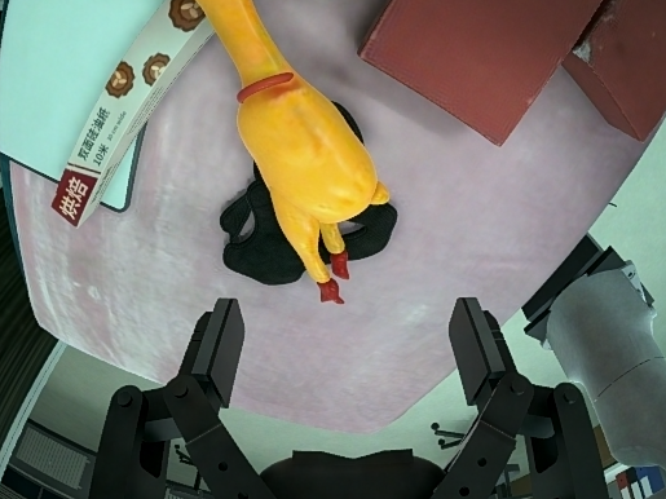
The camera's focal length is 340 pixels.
the yellow rubber chicken seen at (272, 105) distance from viewpoint: 19.1 cm
range to point (354, 241): 31.9 cm
farther target (point (607, 300), point (449, 45)): point (607, 300)
point-to-point distance the yellow rubber chicken seen at (272, 105)–point (354, 241): 16.2 cm
depth reading for point (139, 441): 7.3 cm
line length point (64, 114) to point (607, 300): 64.0 cm
point (467, 343) distance from lens: 11.0 cm
point (64, 114) range from camera: 24.3 cm
